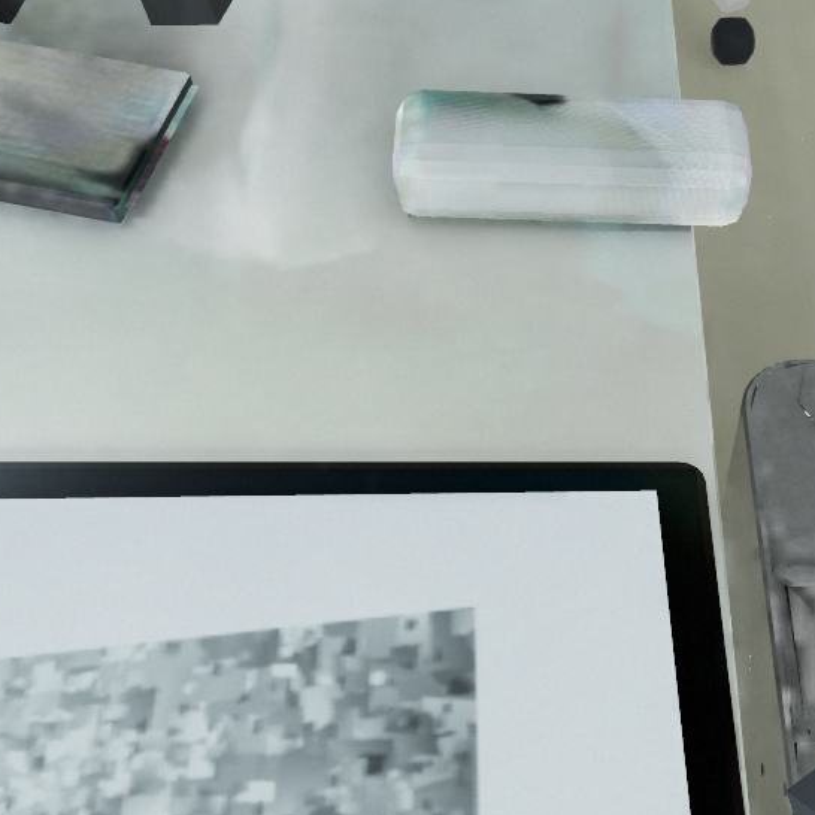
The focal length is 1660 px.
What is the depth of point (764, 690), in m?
1.076
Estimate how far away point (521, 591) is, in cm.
50.0
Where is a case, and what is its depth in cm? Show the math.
Pixel: (615, 184)
Opposite edges: (394, 151), (750, 165)
Apparent size = √((750 - 394)² + (165 - 151)²) = 356 px
Physical size ≈ 12.7 cm
Distance = focal length × physical size / apparent size = 1660 × 12.7 / 356 = 59.2 cm
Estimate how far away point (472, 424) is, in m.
0.547
